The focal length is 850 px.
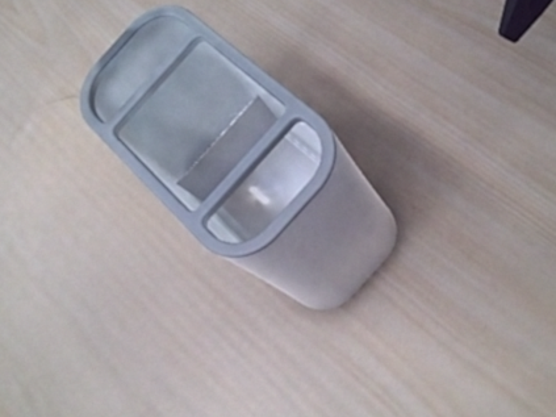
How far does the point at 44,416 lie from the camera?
0.516 meters

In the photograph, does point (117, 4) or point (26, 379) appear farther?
point (117, 4)

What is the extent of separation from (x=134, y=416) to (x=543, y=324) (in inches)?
9.13

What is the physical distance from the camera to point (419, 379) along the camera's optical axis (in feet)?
1.430

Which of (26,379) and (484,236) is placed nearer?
(484,236)

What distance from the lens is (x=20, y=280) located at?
0.560 metres

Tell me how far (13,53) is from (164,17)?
0.803 feet

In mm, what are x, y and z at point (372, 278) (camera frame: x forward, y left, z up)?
(464, -51, -38)

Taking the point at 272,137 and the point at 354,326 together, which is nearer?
the point at 272,137

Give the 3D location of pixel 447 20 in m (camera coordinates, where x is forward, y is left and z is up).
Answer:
(0.500, -0.099, 0.110)

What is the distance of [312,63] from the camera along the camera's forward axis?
52.7 centimetres

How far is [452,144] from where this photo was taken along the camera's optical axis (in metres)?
0.473

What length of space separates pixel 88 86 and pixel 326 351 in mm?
188

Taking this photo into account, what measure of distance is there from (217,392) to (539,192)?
20.4cm

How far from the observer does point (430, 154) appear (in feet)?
1.561

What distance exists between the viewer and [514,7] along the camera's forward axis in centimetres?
34.4

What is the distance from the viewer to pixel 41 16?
0.639m
